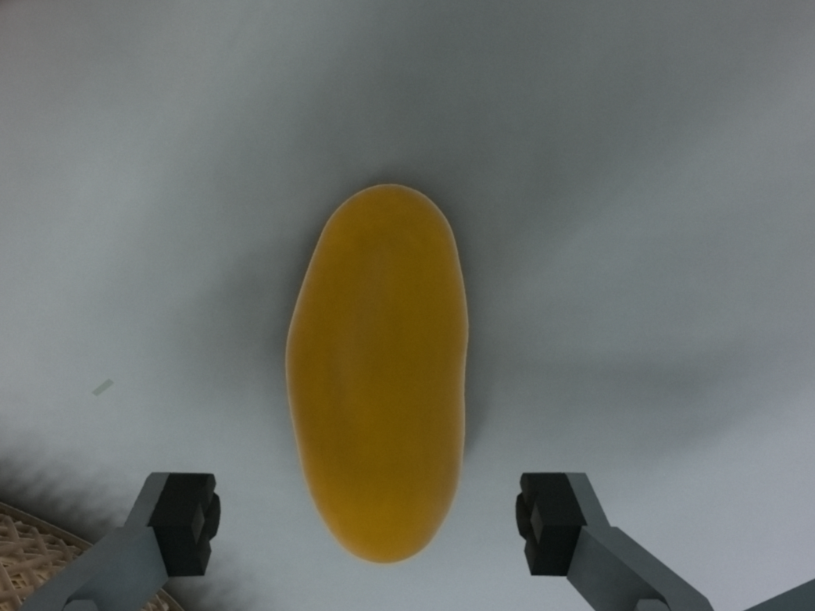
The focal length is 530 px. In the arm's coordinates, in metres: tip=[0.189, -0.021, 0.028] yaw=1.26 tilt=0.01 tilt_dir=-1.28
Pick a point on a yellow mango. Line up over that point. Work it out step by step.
Yellow mango: pixel (365, 370)
Spot straight below the gripper: (368, 448)
Error right in the image ~ -0.001 m
Error up in the image ~ 0.024 m
Image right, in the arm's axes = (cos(yaw), sin(yaw)) = (cos(1.26), sin(1.26)) = (0.306, 0.952)
Image up, in the arm's axes = (-sin(yaw), cos(yaw)) = (-0.952, 0.306)
Move = error right * image right + error up * image up = -0.001 * (0.306, 0.952) + 0.024 * (-0.952, 0.306) = (-0.023, 0.006) m
Target = tip + move = (0.189, -0.021) + (-0.023, 0.006) = (0.166, -0.015) m
Length of the move = sqrt((-0.023)**2 + 0.006**2) = 0.024 m
Already lined up (within 0.02 m)? 0.024 >= 0.02, so no
